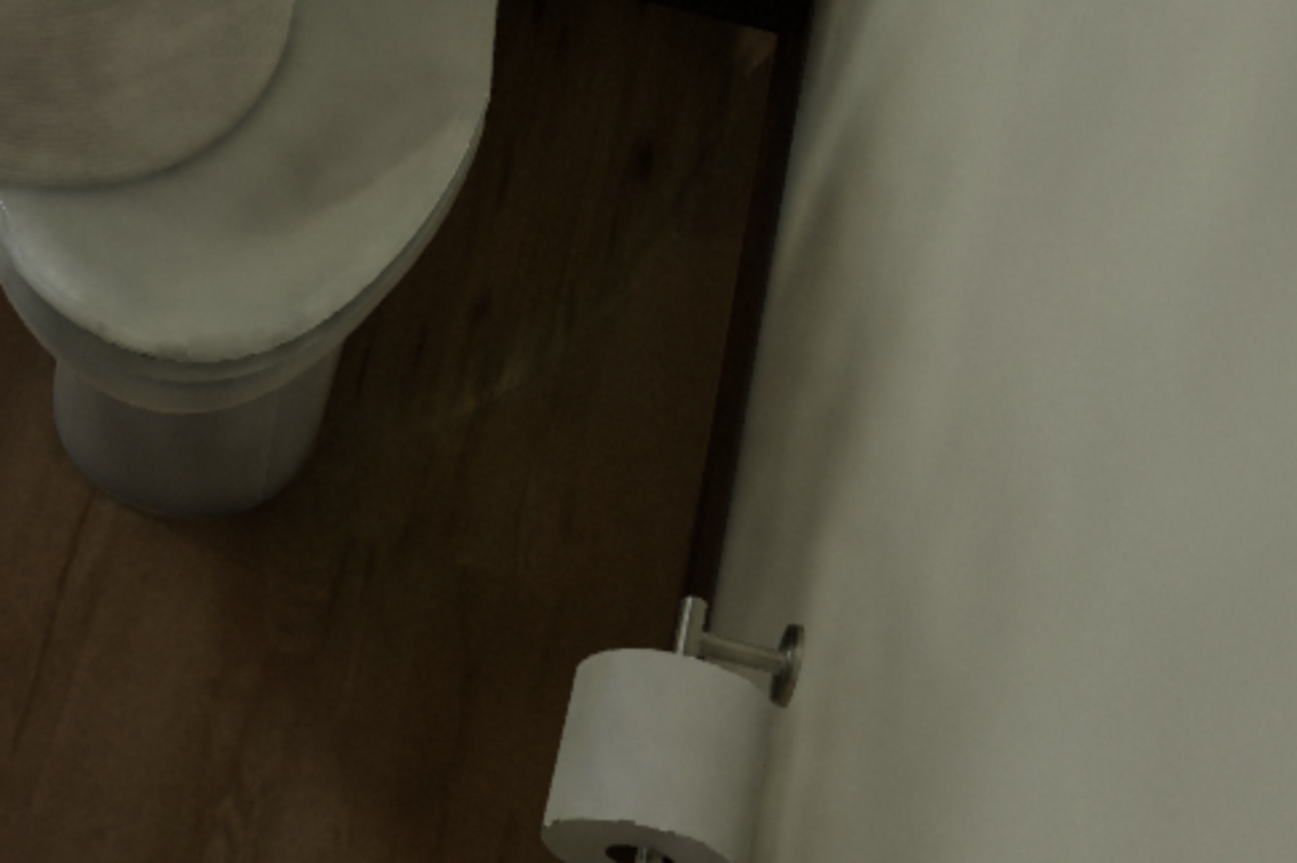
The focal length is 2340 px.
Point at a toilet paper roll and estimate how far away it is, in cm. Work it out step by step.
Location: (665, 754)
Edge pixels: (557, 751), (758, 791)
Span in the image = √((758 − 557)² + (791 − 751)²) = 205 px
True span ≈ 11.6 cm
Depth = focal length × true span / span in the image = 2340 × 11.6 / 205 = 132.4 cm
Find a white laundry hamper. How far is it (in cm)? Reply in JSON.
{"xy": [103, 73], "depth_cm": 146.3}
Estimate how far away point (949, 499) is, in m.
1.092
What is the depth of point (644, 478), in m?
2.007
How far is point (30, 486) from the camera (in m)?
1.939
